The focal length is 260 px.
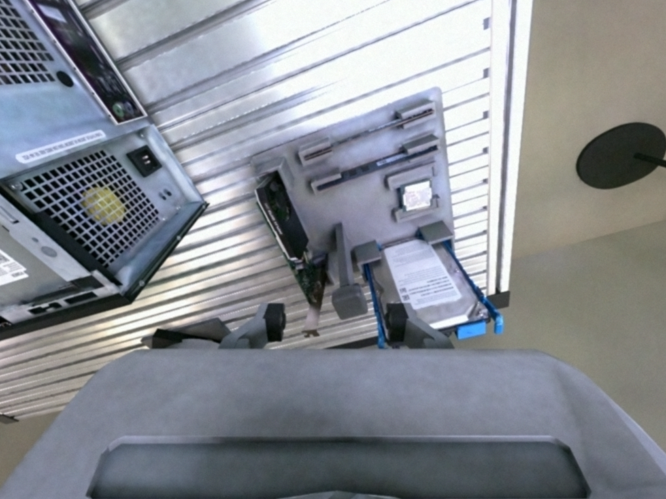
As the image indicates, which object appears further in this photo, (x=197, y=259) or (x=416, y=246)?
(x=197, y=259)

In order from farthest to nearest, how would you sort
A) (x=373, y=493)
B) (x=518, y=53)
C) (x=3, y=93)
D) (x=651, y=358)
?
(x=651, y=358), (x=518, y=53), (x=3, y=93), (x=373, y=493)

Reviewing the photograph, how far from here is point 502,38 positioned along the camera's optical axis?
0.25 metres

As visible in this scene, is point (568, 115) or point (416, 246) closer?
point (416, 246)

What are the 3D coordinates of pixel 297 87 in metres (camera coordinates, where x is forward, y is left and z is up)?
(0.267, 0.036, 0.165)

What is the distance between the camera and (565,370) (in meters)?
0.10

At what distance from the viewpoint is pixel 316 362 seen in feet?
0.36

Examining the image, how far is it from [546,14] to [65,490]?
1.38 m

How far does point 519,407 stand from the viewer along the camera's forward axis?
0.303ft

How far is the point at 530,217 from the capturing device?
1304mm

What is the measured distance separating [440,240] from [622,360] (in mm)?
1187

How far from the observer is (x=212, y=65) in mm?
253

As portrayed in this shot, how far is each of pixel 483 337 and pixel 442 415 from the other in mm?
1305

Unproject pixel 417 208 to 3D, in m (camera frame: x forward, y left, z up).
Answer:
(0.333, -0.108, 0.052)

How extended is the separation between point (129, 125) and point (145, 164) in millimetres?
38

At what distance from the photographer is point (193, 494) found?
72 millimetres

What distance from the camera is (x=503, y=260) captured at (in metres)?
0.41

